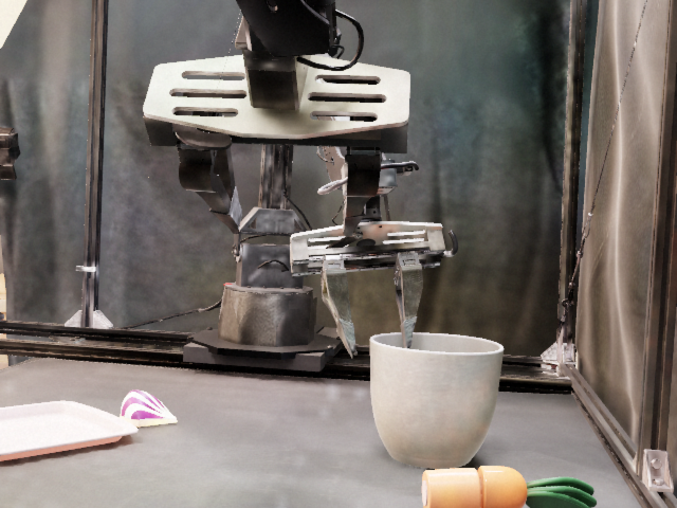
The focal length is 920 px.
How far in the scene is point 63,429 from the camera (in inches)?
35.13

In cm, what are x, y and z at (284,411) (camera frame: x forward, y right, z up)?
(102.5, -6.1, -17.6)

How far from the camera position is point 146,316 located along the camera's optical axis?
1497 mm

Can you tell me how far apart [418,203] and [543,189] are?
0.620ft

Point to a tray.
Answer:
(34, 432)

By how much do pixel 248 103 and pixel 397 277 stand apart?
41.0 cm

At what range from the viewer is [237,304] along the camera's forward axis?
4.028 ft

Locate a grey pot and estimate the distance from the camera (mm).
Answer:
(409,400), 809 mm

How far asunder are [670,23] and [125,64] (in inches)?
37.75

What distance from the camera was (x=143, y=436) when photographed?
890 millimetres

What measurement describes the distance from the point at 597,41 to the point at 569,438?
647mm

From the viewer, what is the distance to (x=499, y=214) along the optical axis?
4.534 ft

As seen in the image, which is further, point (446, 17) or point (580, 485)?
point (446, 17)

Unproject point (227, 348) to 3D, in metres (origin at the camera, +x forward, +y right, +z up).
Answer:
(1.186, -0.143, -0.122)

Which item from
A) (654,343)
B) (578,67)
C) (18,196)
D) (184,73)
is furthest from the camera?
(18,196)

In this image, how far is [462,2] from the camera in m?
1.370

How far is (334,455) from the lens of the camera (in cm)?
85.7

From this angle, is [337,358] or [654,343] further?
[337,358]

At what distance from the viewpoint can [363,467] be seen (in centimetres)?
82.4
